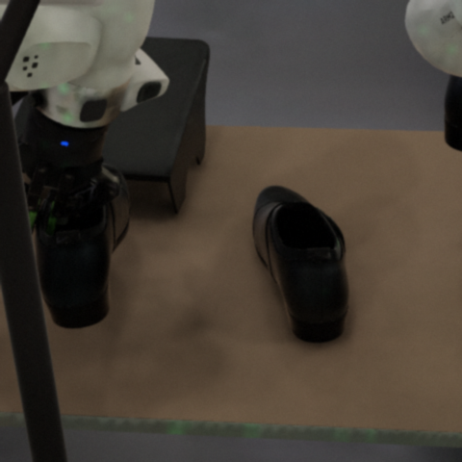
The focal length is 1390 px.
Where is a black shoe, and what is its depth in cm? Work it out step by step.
Position in the image: (286, 243)
Opposite edges: (271, 276), (344, 243)
Apparent size = √((344 - 271)² + (276 - 243)²) = 80 px
True size ≈ 8.6 cm
Distance = focal length × true size / apparent size = 1390 × 8.6 / 80 = 149.4 cm
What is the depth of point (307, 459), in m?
2.610
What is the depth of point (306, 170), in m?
1.746
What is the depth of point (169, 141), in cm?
164.9
